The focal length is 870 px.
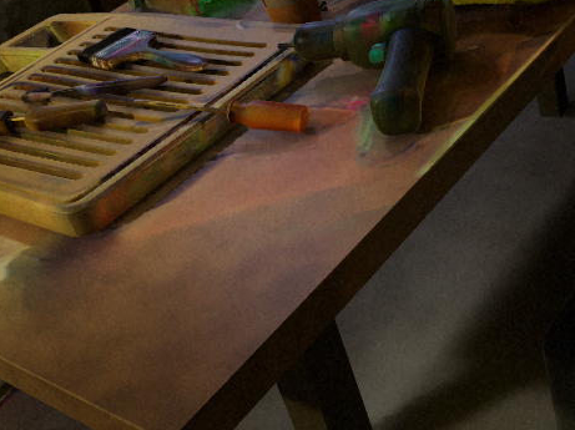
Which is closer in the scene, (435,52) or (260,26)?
(435,52)

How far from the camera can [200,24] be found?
41.62 inches

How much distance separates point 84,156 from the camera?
83.2cm

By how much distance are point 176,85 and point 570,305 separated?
693 millimetres

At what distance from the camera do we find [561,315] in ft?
4.16

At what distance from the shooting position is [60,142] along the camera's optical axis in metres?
0.88

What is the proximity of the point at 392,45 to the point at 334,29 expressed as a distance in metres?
0.08

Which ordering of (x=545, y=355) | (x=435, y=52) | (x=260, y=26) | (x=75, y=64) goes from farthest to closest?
(x=545, y=355)
(x=75, y=64)
(x=260, y=26)
(x=435, y=52)

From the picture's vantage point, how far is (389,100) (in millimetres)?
729

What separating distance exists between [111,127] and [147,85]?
0.226ft

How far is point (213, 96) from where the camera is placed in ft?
2.85

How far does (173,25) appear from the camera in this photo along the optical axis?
1077 mm

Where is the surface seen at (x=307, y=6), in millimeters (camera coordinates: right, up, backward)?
(23, 240, -1005)

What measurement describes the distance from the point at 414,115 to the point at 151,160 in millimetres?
243

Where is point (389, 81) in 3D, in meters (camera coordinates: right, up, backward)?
(0.087, 0.114, -0.746)

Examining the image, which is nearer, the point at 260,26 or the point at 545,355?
the point at 260,26

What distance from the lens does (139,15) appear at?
1.16 m
